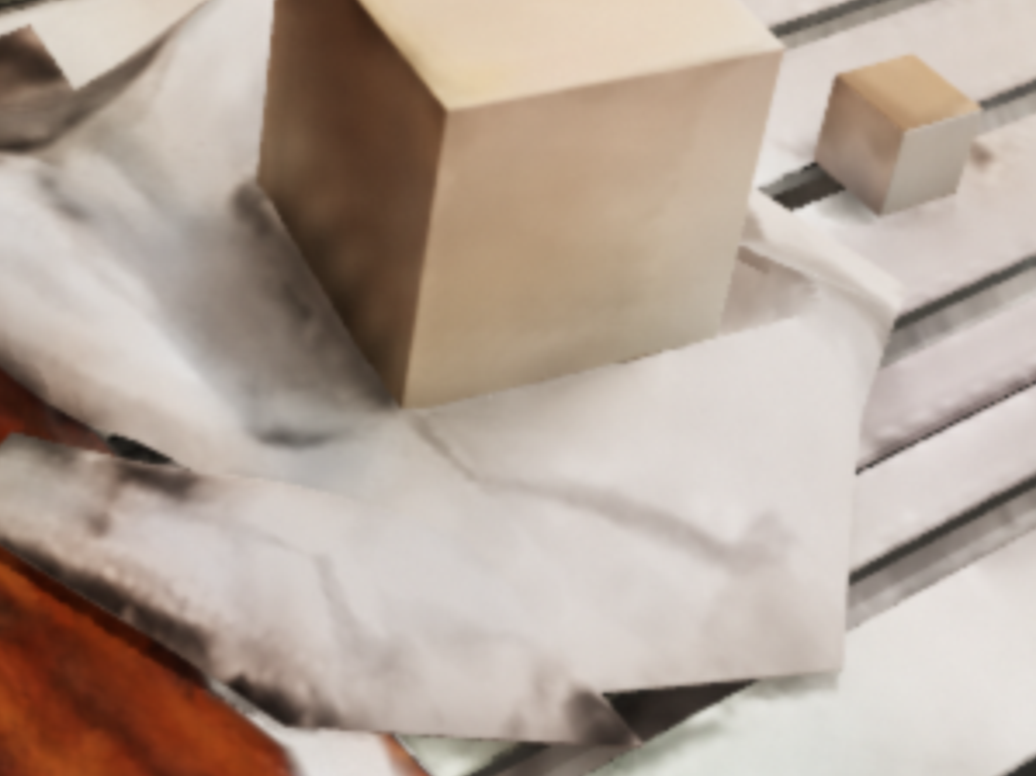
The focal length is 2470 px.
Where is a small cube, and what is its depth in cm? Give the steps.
Position in the image: (912, 157)
Opposite edges: (832, 84), (959, 186)
Apparent size = sqrt((959 - 832)^2 + (186 - 84)^2) = 163 px
Real size ≈ 3.2 cm
Depth = focal length * real size / apparent size = 2470 * 3.2 / 163 = 48.5 cm
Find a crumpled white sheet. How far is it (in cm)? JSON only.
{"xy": [691, 569], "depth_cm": 36.8}
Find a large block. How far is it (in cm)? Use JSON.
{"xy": [493, 71], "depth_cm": 37.0}
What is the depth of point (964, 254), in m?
0.453
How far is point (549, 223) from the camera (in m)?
0.383
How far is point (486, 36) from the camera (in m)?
0.378
